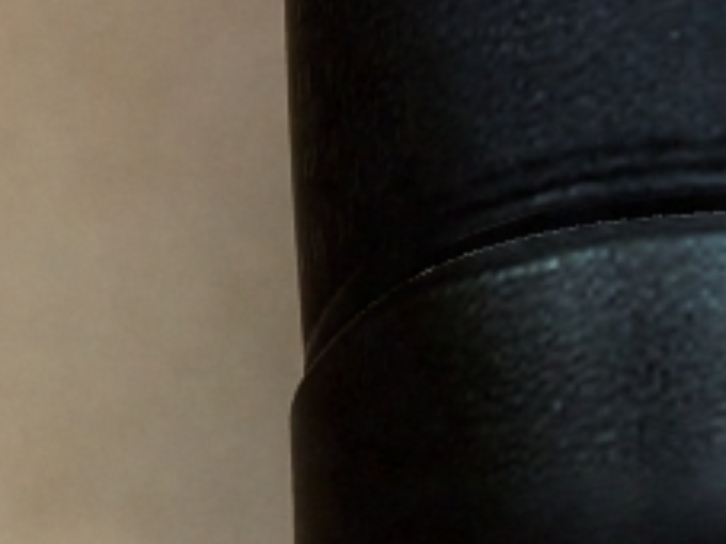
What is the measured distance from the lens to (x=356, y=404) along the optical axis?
0.117 meters

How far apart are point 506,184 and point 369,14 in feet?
0.061

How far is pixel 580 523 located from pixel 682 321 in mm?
13

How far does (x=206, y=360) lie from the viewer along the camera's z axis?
24.7 cm

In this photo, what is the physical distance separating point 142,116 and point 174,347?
0.033 meters

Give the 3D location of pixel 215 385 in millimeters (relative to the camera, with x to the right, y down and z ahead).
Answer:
(-21, 16, 248)

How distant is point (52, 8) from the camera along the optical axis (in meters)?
0.236

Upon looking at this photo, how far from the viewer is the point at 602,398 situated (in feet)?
0.339

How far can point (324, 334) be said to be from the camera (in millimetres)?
125

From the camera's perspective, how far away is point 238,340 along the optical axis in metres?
0.246

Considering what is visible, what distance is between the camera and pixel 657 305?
0.340ft

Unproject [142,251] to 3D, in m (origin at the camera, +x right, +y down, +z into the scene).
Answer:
(-0.031, -0.003, 0.244)

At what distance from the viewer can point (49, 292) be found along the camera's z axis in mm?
247

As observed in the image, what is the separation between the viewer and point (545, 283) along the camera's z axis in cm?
10.7

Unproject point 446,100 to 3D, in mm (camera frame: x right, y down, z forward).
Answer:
(6, -11, 117)
